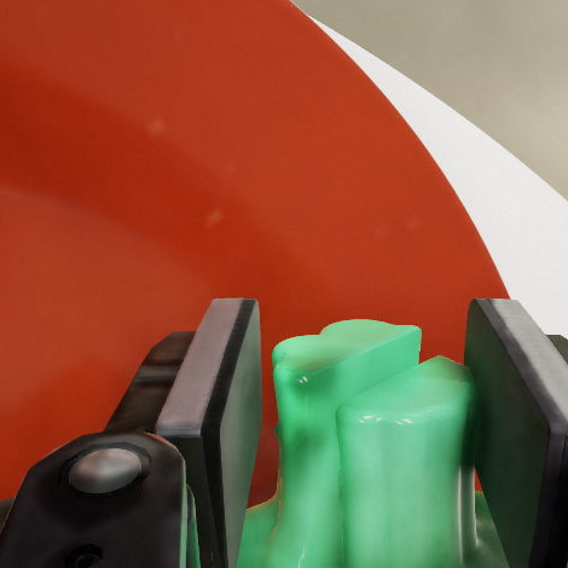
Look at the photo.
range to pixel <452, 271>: 14.0 centimeters
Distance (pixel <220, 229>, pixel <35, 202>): 3.6 centimeters
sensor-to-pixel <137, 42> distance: 12.0 centimeters
